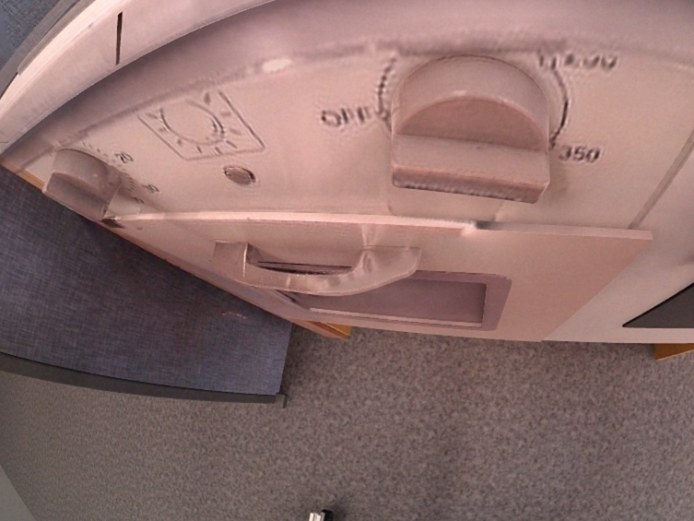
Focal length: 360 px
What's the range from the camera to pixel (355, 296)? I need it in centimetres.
Around 31.0 centimetres

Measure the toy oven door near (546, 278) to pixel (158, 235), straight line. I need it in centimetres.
Around 24.9 centimetres

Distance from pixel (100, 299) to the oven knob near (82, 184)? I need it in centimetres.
Around 24.6 centimetres

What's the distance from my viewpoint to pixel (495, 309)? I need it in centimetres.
Around 25.5 centimetres

